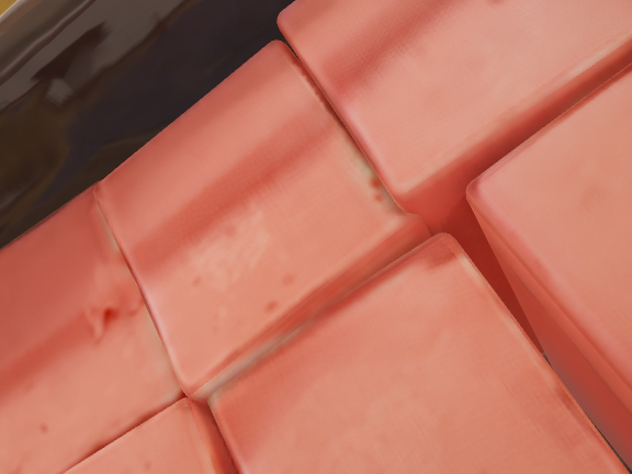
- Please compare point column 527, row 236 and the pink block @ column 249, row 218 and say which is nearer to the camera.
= point column 527, row 236
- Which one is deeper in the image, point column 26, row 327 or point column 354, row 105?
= point column 26, row 327
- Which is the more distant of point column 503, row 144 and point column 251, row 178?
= point column 251, row 178
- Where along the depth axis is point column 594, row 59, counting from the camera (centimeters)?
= 17.2
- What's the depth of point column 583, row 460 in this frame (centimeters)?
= 16.0
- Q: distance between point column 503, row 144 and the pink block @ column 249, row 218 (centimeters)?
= 7.8
